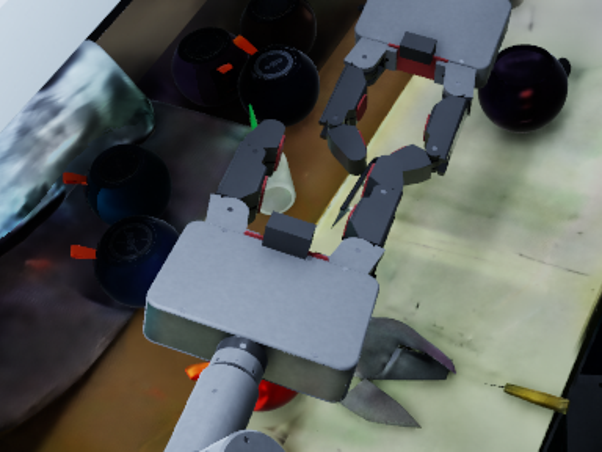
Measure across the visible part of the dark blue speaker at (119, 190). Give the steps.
Physical size: about 13.1 cm
Edges: (89, 207), (166, 164)
Size in pixels = sqrt((166 - 89)^2 + (207 - 164)^2) = 88 px
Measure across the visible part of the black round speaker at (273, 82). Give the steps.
Physical size: about 13.1 cm
Edges: (238, 77), (319, 90)
Size in pixels = sqrt((319 - 238)^2 + (90 - 77)^2) = 82 px
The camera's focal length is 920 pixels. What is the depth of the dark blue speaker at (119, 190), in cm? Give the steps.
Distance = focal length * physical size / size in pixels = 920 * 13.1 / 88 = 137.0 cm
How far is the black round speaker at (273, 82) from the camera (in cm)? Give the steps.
Distance = focal length * physical size / size in pixels = 920 * 13.1 / 82 = 147.0 cm
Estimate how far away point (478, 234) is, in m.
1.31
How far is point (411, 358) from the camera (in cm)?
119.6
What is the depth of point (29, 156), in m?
1.46
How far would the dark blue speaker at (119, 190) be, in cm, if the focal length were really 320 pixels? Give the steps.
Distance = focal length * physical size / size in pixels = 320 * 13.1 / 88 = 47.6 cm
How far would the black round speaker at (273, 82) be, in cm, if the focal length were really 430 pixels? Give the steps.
Distance = focal length * physical size / size in pixels = 430 * 13.1 / 82 = 68.7 cm
